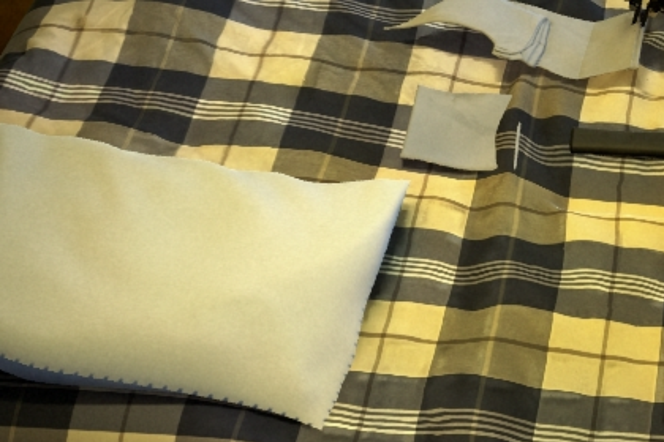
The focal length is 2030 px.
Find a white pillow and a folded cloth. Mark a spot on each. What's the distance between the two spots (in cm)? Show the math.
White pillow: pixel (83, 259), depth: about 277.6 cm
Folded cloth: pixel (459, 122), depth: about 315.2 cm
Difference across the image: about 55.2 cm
Depth difference = 315.2 - 277.6 = 37.6 cm
Distance = sqrt(difference across the image^2 + depth difference^2) = sqrt(55.2^2 + 37.6^2) = 66.8 cm
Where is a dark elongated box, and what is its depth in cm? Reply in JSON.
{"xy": [658, 141], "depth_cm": 309.1}
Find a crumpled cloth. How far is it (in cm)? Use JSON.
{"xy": [527, 24], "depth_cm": 327.8}
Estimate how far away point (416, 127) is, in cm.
313.1
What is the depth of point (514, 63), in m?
3.281
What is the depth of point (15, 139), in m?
2.980
